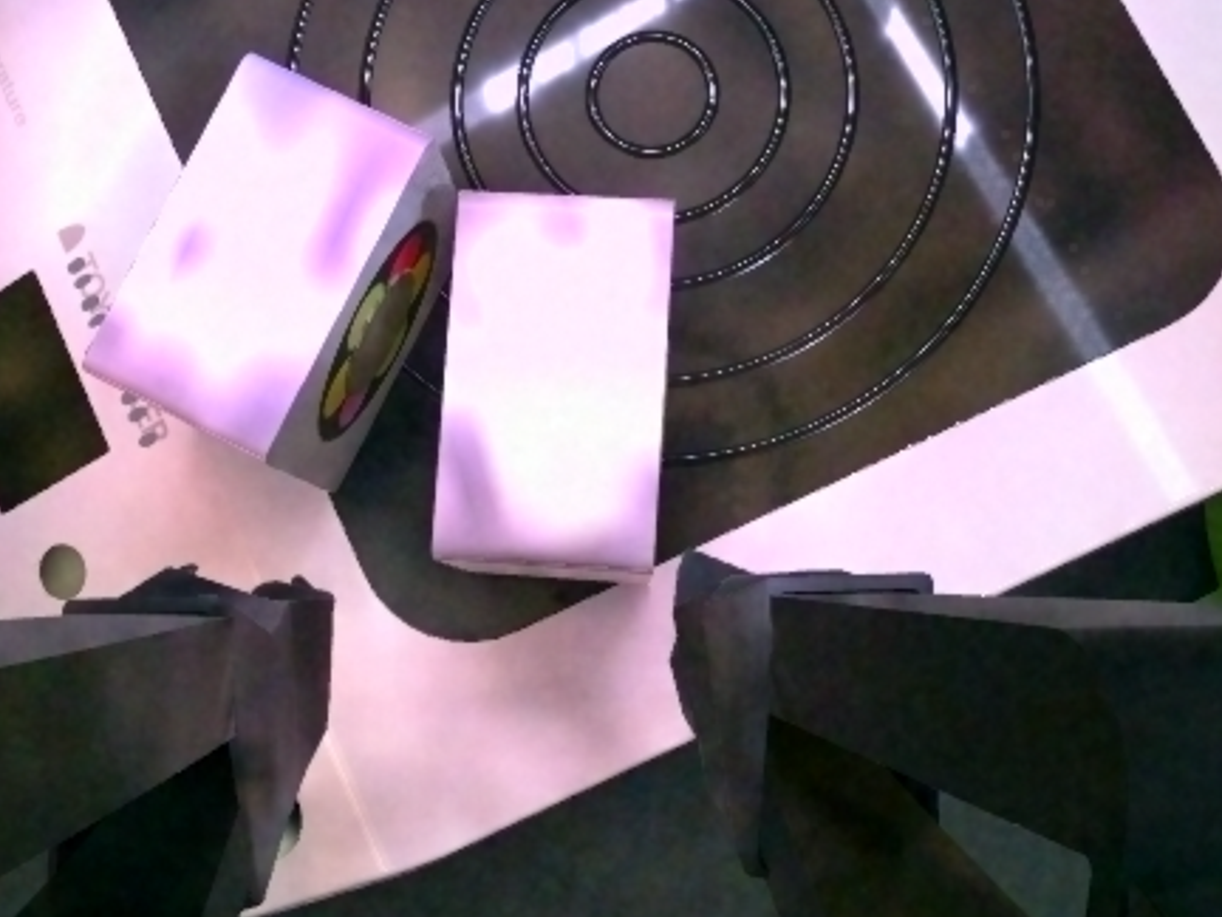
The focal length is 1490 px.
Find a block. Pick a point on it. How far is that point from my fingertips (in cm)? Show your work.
Where the fingertips would meet: at (500, 609), depth ≈ 14.3 cm
Block: at (595, 352), depth ≈ 14.6 cm
Ahead = object depth − fingertip depth = 14.6 − 14.3 = 0.3 cm
Right of the fingertips ≈ 0.9 cm
Down from the fingertips ≈ -2.5 cm
Total distance = √(ahead² + right² + down²) = √(0.3² + 0.9² + (-2.5)²) = 2.7 cm
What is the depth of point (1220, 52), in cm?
18.2
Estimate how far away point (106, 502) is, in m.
0.193
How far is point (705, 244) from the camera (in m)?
0.185
